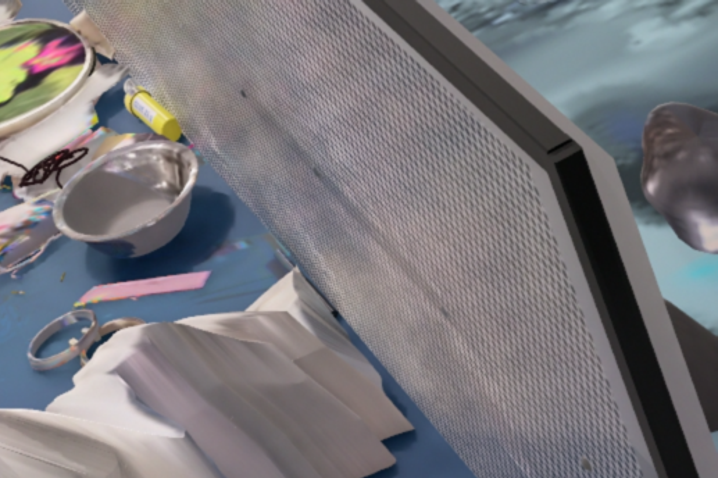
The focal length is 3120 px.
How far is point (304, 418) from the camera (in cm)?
270.1
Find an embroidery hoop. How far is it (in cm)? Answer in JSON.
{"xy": [54, 67], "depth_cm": 345.1}
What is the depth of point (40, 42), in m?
3.504
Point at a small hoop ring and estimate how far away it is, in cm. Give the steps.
Pixel: (81, 316)
Endpoints: (29, 362), (95, 318)
Span in pixels = √((95 − 29)² + (362 − 318)²) = 79 px
Actual span ≈ 7.8 cm
Depth = focal length × actual span / span in pixels = 3120 × 7.8 / 79 = 308.1 cm
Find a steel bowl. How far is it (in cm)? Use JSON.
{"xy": [139, 189], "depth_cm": 321.9}
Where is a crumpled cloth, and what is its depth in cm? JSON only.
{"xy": [156, 428], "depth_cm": 259.2}
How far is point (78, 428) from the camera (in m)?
2.635
